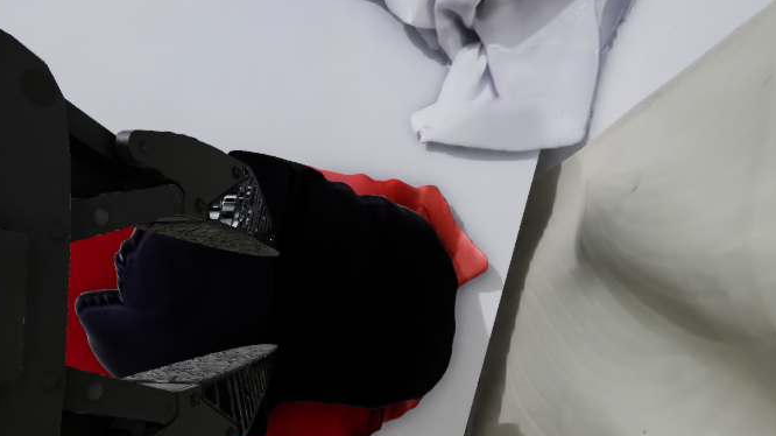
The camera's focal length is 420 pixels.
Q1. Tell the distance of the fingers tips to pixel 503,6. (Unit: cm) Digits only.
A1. 25.4

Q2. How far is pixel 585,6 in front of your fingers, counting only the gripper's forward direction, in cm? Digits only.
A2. 10.5

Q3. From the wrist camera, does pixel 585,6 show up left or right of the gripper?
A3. right

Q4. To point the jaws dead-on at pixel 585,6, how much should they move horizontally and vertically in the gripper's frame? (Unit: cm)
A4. 17.4 to the right and 20.2 up

